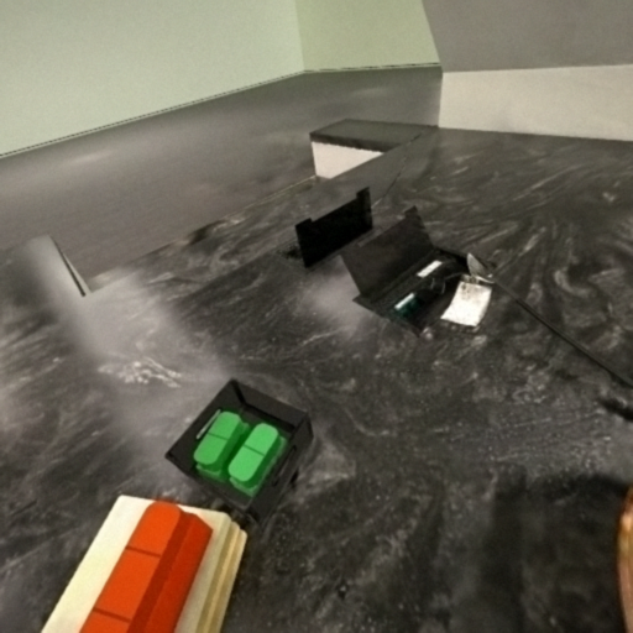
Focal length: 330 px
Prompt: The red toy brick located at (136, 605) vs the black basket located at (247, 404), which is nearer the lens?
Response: the red toy brick

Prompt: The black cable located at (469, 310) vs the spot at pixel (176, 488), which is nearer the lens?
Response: the spot at pixel (176, 488)

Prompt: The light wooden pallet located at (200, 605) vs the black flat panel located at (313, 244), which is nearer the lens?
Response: the light wooden pallet

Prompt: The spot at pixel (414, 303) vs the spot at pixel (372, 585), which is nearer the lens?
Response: the spot at pixel (372, 585)

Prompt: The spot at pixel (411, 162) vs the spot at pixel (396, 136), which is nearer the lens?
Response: the spot at pixel (411, 162)

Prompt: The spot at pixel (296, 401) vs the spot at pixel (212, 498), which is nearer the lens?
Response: the spot at pixel (212, 498)

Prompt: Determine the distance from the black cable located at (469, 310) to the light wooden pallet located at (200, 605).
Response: 17.6 in

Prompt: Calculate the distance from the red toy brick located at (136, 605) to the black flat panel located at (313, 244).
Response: Close to 21.5 in.

